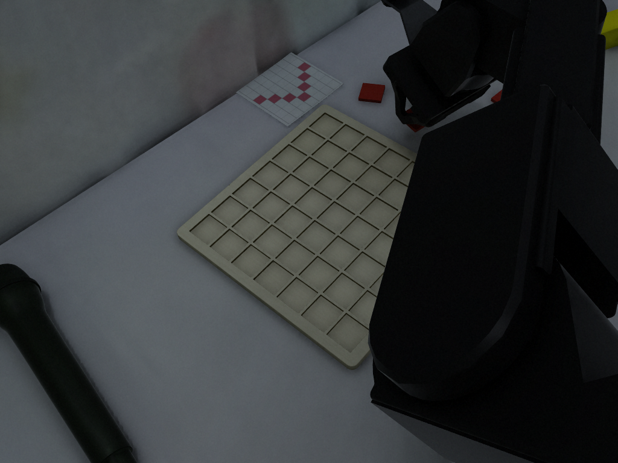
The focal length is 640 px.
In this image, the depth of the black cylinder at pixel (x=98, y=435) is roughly 48.9 cm.
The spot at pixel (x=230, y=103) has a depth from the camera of 73.7 cm.
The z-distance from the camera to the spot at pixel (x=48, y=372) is 51.9 cm.
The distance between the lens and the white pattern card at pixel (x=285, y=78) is 75.1 cm.
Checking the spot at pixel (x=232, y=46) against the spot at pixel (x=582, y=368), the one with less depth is the spot at pixel (x=582, y=368).
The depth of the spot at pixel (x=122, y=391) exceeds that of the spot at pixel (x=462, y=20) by 7.8 cm.
